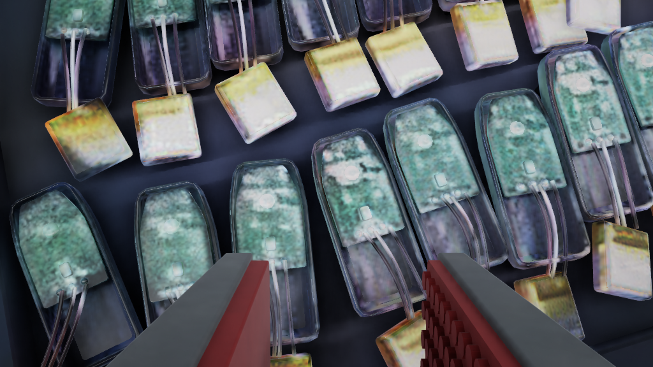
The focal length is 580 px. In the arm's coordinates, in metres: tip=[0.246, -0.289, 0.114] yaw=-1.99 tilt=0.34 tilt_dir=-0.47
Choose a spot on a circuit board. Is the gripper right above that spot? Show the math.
Circuit board: at (58, 81)
Going straight down, the gripper lands at: (334, 319)
Offset right in the image ≈ -0.076 m
Offset up in the image ≈ 0.064 m
Image right, in the arm's axes = (cos(yaw), sin(yaw)) = (cos(-1.99), sin(-1.99)) = (-0.407, -0.913)
Image up, in the arm's axes = (-sin(yaw), cos(yaw)) = (0.913, -0.407)
Move = offset right × image right + offset up × image up = -0.076 × (-0.407, -0.913) + 0.064 × (0.913, -0.407) = (0.089, 0.043) m
Goal = tip + move = (0.246, -0.289) + (0.089, 0.043) = (0.335, -0.246) m
Distance to move = √(0.089² + 0.043²) = 0.099 m
Lined up (within 0.02 m)? 0.099 ≥ 0.02, so no
